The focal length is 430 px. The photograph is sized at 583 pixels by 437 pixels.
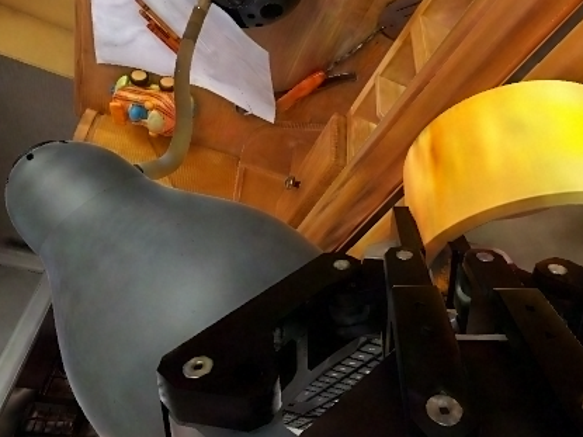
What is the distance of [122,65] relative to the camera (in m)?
0.671

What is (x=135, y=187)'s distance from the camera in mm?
209

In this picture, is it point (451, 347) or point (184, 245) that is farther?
point (184, 245)

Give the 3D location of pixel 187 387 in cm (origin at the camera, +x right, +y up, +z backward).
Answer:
(-1.8, -3.0, -8.2)

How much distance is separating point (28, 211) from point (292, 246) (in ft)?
0.373

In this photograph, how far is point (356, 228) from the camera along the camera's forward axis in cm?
30.2

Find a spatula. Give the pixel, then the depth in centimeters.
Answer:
[391, 24], 54.8 centimeters

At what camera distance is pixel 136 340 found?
6.46 inches

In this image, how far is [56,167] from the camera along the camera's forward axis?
201 millimetres

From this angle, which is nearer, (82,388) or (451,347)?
(451,347)

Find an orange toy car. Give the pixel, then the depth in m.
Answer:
(135, 93), 0.671 m

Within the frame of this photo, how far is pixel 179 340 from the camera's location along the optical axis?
161 millimetres

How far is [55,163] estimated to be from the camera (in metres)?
0.203

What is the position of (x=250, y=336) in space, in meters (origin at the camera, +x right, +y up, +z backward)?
(-0.008, -0.024, -0.093)

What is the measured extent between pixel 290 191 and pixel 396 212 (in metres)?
0.451

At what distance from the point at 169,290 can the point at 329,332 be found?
0.235 ft

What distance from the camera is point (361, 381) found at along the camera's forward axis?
85 mm

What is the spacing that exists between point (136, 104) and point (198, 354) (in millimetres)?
669
